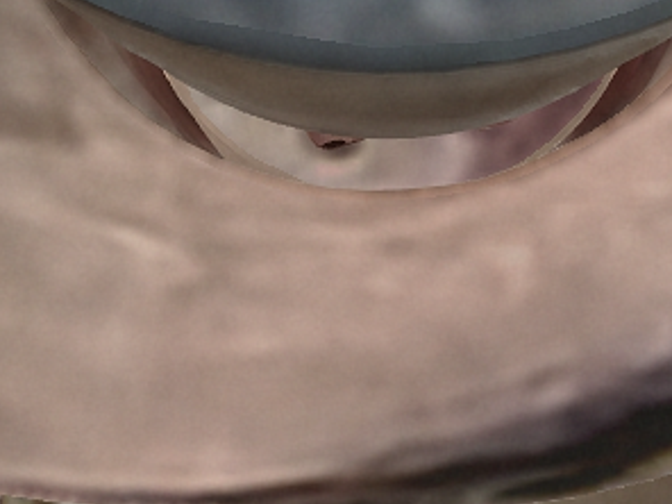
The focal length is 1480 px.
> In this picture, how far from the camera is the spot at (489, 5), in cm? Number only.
9.7
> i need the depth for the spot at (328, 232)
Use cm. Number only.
20.4
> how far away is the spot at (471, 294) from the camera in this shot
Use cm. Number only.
19.3
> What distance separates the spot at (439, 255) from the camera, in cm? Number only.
20.0
